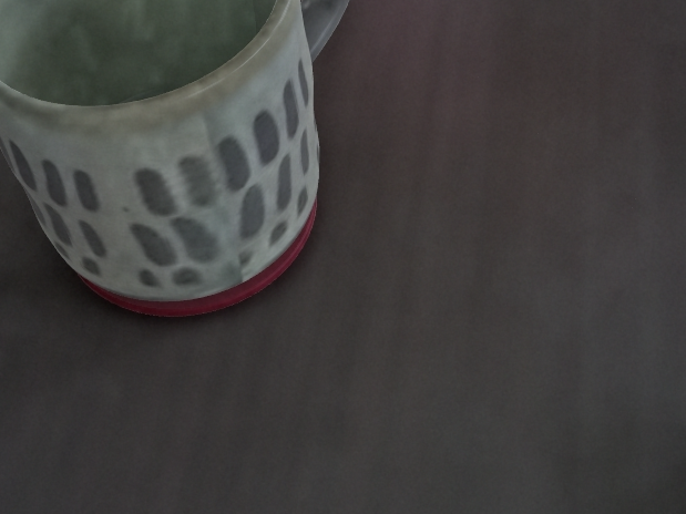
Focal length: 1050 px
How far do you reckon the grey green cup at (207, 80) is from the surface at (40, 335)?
Approximately 12.0 centimetres.
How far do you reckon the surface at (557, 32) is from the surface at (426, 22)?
Approximately 5.0 centimetres.
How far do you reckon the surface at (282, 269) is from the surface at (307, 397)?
Approximately 4.6 centimetres.
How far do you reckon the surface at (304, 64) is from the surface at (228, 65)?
Approximately 4.1 centimetres.
